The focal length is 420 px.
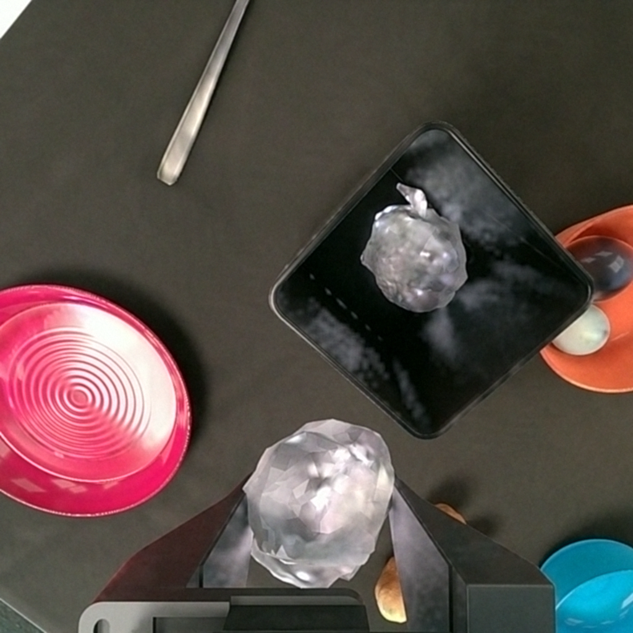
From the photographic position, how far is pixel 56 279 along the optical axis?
0.30 meters

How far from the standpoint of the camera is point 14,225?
292mm

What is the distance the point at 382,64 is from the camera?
26.2 centimetres

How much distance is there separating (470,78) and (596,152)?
9.7 centimetres

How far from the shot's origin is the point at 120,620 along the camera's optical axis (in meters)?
0.09

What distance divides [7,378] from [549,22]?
447 mm

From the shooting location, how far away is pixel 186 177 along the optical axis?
11.09 inches

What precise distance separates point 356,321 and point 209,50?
0.642 feet

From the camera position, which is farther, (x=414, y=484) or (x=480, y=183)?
(x=414, y=484)

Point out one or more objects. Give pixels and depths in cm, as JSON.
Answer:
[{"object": "silver fork", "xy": [186, 138], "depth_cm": 27.2}]

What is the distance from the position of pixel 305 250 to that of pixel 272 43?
175mm

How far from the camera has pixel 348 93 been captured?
266mm

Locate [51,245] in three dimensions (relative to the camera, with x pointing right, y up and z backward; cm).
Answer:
(-18.8, 5.0, -29.5)

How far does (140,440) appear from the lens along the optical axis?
1.091 feet

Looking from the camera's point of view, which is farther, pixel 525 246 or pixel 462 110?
pixel 462 110

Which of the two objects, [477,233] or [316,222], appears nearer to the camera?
[477,233]

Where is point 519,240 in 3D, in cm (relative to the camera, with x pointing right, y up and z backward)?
(9.2, 3.4, -18.8)

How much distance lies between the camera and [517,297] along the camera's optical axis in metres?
0.21
